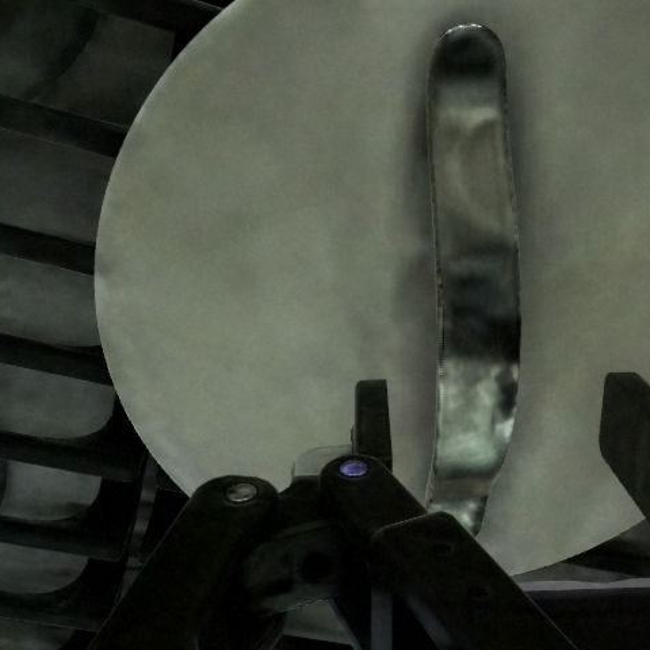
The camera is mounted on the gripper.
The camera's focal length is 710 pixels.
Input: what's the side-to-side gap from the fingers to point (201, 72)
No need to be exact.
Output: 3 in to the left
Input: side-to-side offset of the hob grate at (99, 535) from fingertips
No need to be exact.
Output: 5 in to the left
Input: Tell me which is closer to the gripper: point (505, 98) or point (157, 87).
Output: point (505, 98)
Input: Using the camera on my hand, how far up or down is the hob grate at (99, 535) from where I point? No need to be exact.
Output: 3 in down
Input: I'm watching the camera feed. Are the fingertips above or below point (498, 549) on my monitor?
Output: above
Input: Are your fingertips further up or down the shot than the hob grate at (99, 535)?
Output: up
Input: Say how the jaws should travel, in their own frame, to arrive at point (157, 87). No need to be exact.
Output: 3 in to the left, then 3 in up, then 1 in forward
